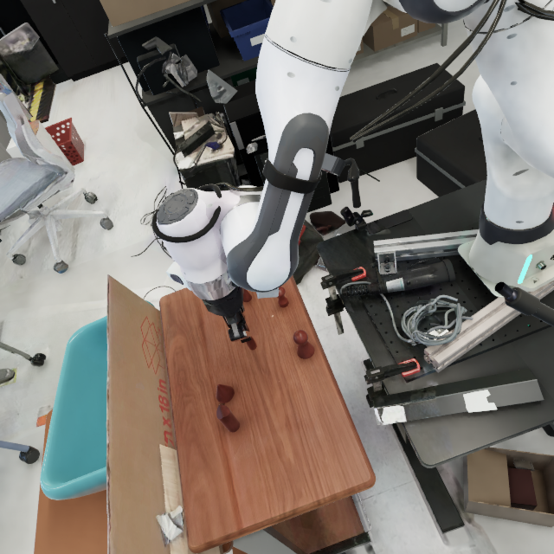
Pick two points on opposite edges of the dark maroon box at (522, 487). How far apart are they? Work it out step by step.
Real span ≈ 6.4 cm
Edge pixels: (509, 489), (533, 487)
Apparent span = sqrt((533 - 509)^2 + (489 - 487)^2) = 24 px
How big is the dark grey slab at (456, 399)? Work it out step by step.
Real span ≈ 29.0 cm
Edge pixels: (375, 414), (538, 384)
Apparent span = sqrt((538 - 375)^2 + (414 - 384)^2) = 166 px
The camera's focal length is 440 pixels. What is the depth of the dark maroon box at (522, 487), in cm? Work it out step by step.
Distance from the camera = focal length * real span / apparent span = 440 * 6.4 / 24 = 117.3 cm
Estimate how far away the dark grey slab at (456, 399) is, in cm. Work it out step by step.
Distance from the camera = focal length * real span / apparent span = 440 * 29.0 / 166 = 76.9 cm
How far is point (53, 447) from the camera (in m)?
0.923
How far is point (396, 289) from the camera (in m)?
0.973
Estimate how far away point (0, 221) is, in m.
2.213
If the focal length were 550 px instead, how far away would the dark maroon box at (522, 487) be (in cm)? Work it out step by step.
Distance from the camera = focal length * real span / apparent span = 550 * 6.4 / 24 = 146.7 cm
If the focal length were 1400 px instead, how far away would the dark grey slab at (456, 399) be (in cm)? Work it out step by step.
Distance from the camera = focal length * real span / apparent span = 1400 * 29.0 / 166 = 244.6 cm
